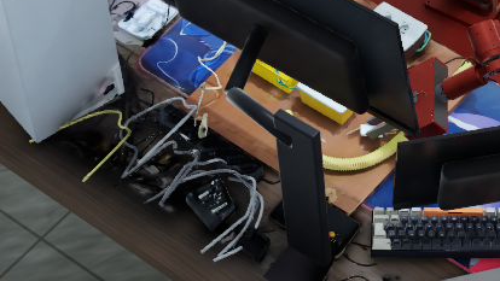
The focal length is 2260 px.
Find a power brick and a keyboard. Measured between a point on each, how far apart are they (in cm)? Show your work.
Power brick: pixel (208, 203), depth: about 435.8 cm
Keyboard: pixel (410, 240), depth: about 426.8 cm
Difference in the image plane: about 39.3 cm
Depth difference = 435.8 - 426.8 = 9.0 cm
Distance = sqrt(difference in the image plane^2 + depth difference^2) = sqrt(39.3^2 + 9.0^2) = 40.3 cm
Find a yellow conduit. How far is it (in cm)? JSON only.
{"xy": [348, 163], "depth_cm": 438.8}
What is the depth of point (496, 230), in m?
4.28
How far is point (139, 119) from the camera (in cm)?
452.0
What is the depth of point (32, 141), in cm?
448.9
